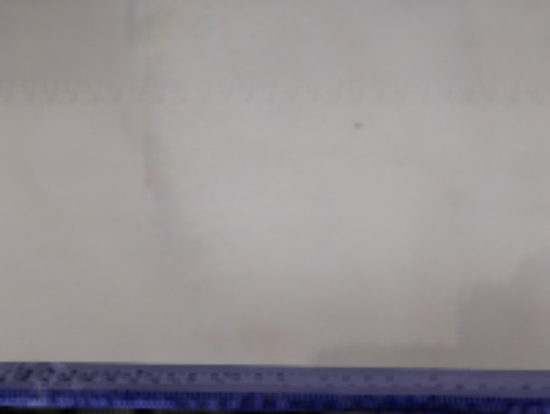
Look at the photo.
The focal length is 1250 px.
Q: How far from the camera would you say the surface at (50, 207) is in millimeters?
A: 169
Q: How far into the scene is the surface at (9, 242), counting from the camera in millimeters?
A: 169
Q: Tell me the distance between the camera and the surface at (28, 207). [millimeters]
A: 169
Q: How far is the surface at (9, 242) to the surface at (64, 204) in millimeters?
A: 9
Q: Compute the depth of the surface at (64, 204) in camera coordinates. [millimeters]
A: 168
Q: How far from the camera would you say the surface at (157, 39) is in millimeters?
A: 167
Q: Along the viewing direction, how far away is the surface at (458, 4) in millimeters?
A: 158
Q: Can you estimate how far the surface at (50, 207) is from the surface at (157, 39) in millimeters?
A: 26
